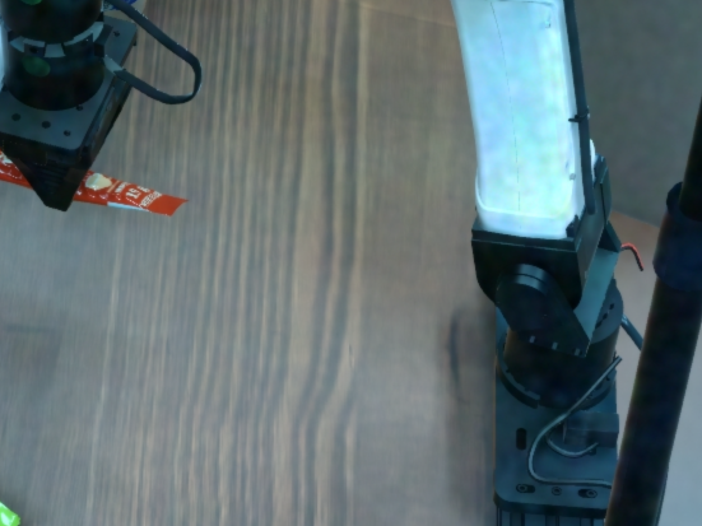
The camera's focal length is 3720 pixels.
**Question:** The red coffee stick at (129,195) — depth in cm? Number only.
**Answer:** 216

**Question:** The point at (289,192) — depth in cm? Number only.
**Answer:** 229

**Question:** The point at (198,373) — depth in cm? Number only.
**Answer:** 220

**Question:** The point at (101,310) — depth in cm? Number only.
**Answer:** 222

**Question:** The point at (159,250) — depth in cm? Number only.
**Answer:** 225

